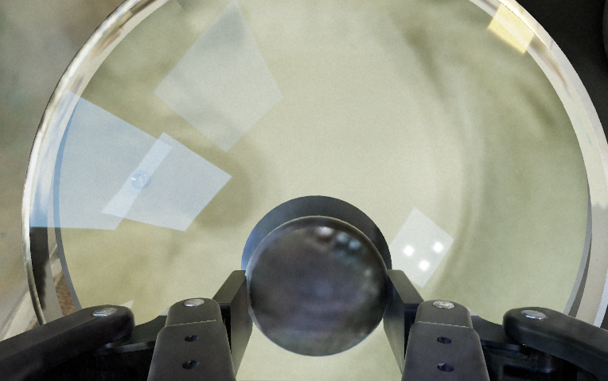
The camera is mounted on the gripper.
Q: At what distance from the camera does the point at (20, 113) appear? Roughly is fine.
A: Estimated at 0.63 metres.
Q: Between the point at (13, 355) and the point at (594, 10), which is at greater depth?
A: The point at (594, 10) is farther.
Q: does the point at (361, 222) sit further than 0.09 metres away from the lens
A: yes
